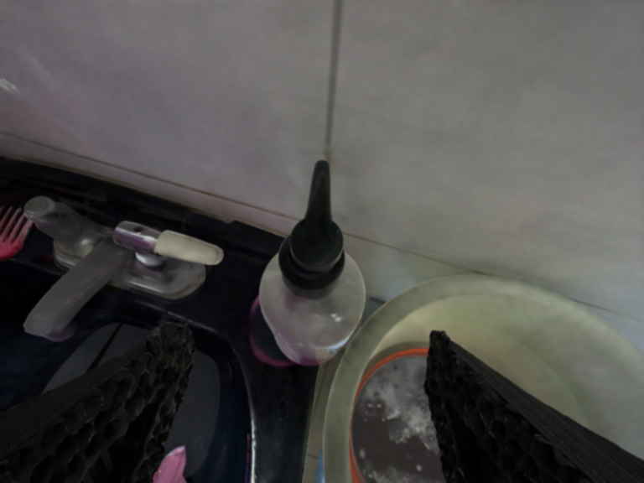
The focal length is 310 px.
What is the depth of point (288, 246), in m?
0.132
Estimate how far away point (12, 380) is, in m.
0.383
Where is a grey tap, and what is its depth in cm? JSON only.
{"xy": [79, 238], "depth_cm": 29.4}
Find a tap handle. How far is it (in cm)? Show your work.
Location: (154, 240)
Edges: (114, 232), (222, 256)
Size in the image = sqrt((222 - 114)^2 + (256 - 232)^2) = 111 px
Actual size ≈ 8.4 cm
Depth = focal length * actual size / size in the image = 310 * 8.4 / 111 = 23.5 cm
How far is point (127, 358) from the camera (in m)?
0.070
